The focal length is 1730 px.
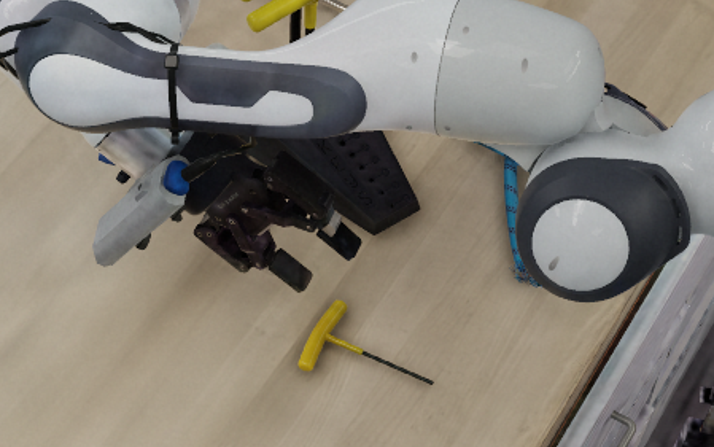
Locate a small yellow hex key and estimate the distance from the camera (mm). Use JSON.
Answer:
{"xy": [315, 345], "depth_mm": 1524}

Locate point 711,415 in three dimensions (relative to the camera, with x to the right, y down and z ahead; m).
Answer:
(0.344, 0.186, 1.675)

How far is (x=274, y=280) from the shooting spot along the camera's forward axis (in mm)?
1582

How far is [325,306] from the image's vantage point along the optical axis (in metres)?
1.57

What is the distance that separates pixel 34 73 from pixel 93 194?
15.62 inches

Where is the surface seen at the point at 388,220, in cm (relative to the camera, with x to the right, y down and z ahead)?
(3.0, -0.3, 161.9)

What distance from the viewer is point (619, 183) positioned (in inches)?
46.93

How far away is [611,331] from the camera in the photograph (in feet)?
5.16

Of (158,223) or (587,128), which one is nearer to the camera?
(587,128)

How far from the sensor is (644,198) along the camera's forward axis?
1193 mm

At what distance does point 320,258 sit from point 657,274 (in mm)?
344

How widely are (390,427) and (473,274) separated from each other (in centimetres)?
18.5

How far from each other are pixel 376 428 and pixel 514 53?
1.335ft

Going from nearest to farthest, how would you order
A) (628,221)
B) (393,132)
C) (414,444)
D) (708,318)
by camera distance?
(628,221), (414,444), (393,132), (708,318)

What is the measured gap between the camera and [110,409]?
4.881 ft

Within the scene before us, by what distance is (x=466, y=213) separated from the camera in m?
1.64

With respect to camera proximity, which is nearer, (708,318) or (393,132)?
(393,132)

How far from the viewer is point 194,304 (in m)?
1.56
